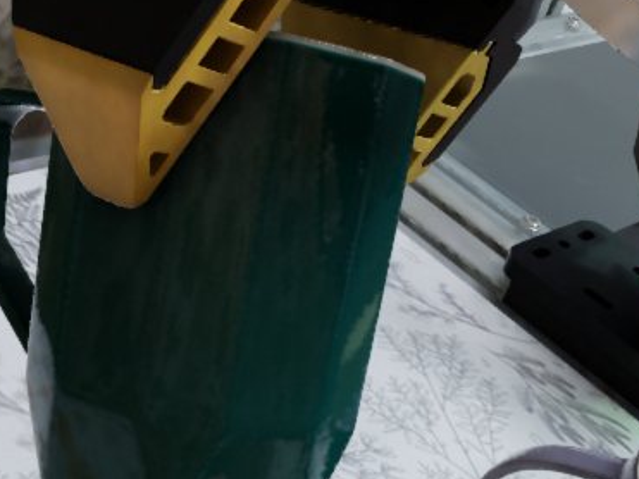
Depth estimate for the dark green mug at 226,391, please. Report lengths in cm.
around 30.3 cm

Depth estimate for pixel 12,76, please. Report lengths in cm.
around 70.7 cm

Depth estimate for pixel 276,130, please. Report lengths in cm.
around 30.1 cm

